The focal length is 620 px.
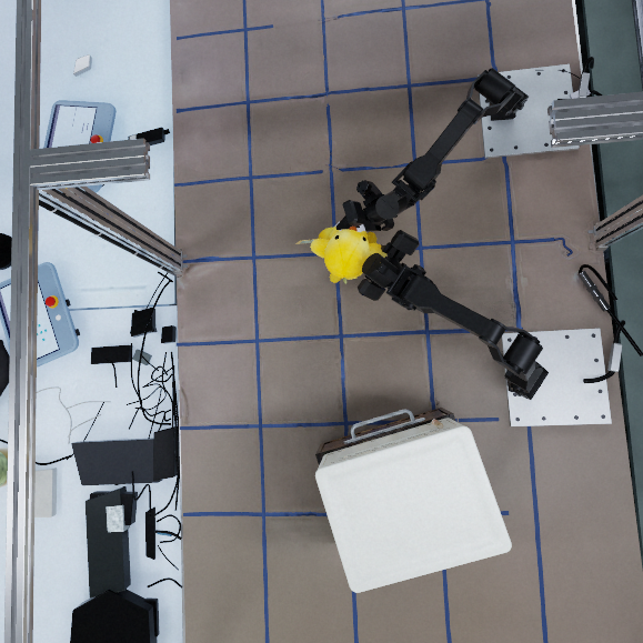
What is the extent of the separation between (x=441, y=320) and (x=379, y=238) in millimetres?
289

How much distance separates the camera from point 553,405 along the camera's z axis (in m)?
1.695

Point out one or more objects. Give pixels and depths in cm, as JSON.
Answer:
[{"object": "white box", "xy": [417, 505], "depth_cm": 128.0}, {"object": "yellow plush toy", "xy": [348, 263], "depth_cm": 147.8}]

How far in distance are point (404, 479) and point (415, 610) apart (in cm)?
60.3

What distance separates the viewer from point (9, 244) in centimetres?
191.0

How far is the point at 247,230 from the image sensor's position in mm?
1803

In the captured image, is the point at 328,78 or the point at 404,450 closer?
the point at 404,450

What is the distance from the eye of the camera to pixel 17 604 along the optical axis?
88.8cm

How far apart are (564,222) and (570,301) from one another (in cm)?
21.7

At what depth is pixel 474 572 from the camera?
5.542 ft

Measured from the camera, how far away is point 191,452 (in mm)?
1760

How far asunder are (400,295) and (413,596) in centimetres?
82.6

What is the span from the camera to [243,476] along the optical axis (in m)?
1.745

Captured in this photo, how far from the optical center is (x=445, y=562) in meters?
1.265

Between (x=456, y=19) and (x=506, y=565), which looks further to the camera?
(x=456, y=19)

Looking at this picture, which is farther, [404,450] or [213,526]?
[213,526]

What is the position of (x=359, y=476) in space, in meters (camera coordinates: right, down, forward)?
(0.073, 0.317, 1.291)

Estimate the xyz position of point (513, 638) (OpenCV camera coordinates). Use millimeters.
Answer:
(484, 807, 1671)
